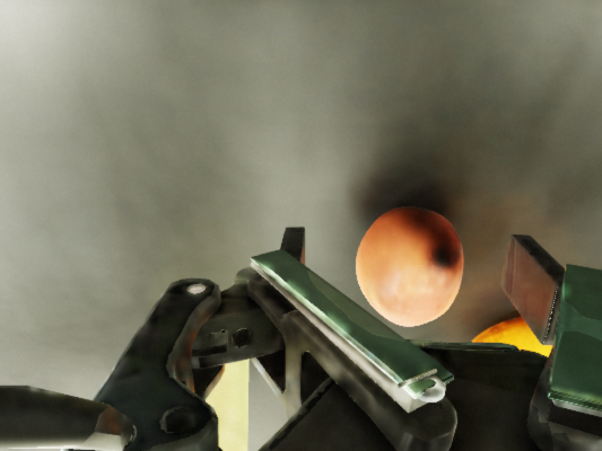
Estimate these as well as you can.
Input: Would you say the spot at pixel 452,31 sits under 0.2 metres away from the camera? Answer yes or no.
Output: yes
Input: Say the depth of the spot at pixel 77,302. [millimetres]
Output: 253 millimetres
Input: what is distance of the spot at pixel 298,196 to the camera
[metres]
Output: 0.188 metres
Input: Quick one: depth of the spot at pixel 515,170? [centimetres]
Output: 17.1 centimetres
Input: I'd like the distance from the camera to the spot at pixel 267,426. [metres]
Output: 0.364 metres
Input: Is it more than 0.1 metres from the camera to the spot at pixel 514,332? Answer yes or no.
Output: yes
